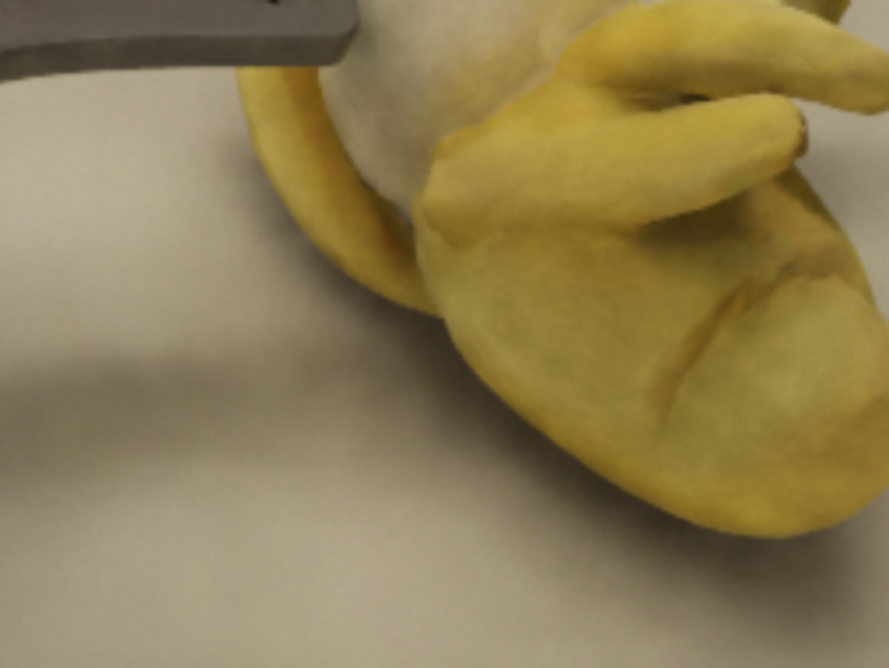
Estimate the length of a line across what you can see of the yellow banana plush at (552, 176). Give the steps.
Physical span ≈ 10.2 cm
Endpoints: (241, 105), (853, 246)
Span in the image = √((853 − 241)² + (246 − 105)²) = 628 px
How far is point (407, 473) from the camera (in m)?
0.600
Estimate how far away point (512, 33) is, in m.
0.587
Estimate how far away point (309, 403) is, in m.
0.609
